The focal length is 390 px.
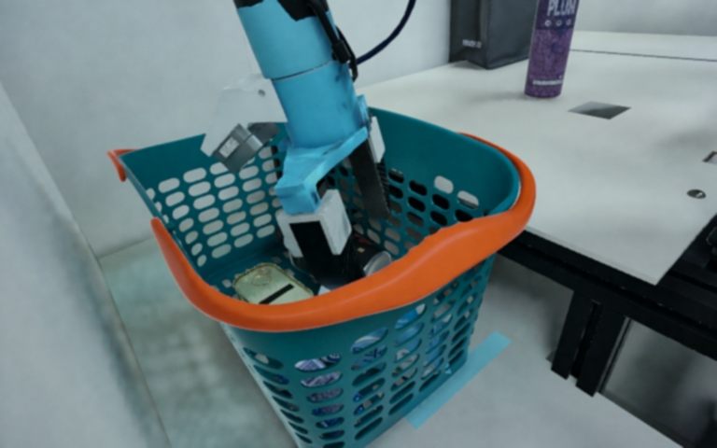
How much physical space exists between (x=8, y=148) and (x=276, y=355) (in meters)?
0.225

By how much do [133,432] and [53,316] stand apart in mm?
87

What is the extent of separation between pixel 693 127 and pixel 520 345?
0.363m

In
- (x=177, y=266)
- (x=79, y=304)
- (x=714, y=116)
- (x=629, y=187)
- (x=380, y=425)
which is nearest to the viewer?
(x=177, y=266)

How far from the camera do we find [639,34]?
3.561 ft

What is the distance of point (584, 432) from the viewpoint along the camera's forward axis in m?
0.326

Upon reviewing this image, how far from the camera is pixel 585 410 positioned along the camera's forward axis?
0.343 meters

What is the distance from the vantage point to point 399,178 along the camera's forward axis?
44.7 centimetres

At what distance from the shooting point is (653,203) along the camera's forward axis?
0.346 metres

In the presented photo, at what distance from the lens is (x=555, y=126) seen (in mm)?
525

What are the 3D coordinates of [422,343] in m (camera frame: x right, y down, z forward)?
(0.047, 0.089, 0.289)

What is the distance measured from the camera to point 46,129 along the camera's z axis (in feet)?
1.631

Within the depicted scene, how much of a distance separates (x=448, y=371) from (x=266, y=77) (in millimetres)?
291

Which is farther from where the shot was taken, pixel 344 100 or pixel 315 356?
pixel 344 100

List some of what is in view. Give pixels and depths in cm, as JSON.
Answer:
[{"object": "teal basket", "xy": [380, 298], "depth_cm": 19.9}, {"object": "purple can", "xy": [545, 55], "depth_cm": 59.3}]

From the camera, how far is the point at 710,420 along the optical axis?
388mm

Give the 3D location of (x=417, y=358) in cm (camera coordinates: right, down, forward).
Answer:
(4.6, 10.4, 29.9)

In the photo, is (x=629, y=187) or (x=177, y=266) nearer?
(x=177, y=266)
